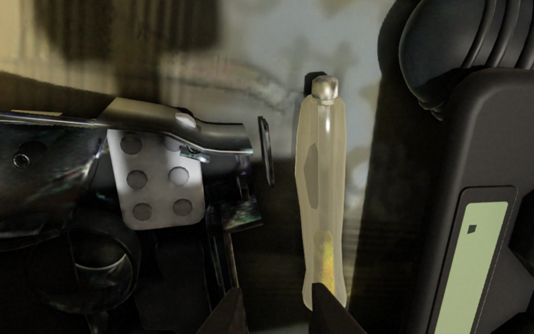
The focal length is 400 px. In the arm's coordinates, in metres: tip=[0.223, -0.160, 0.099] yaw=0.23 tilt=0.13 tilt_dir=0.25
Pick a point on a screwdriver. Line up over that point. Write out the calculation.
Screwdriver: pixel (329, 126)
Going straight down, the gripper lands at: (264, 247)
Gap right in the image: about 0.020 m
Gap up in the image: about 0.046 m
Image right, in the arm's axes = (cos(yaw), sin(yaw)) = (cos(0.23), sin(0.23)) = (0.974, 0.228)
Image up, in the arm's axes = (-sin(yaw), cos(yaw)) = (-0.228, 0.974)
Move = gap right * image right + gap up * image up = 0.020 * (0.974, 0.228) + 0.046 * (-0.228, 0.974) = (0.009, 0.049) m
Goal = tip + move = (0.223, -0.160) + (0.009, 0.049) = (0.232, -0.111) m
Distance to move = sqrt(0.009^2 + 0.049^2) = 0.050 m
Lined up before the move (within 0.02 m)? 0.050 >= 0.02, so no
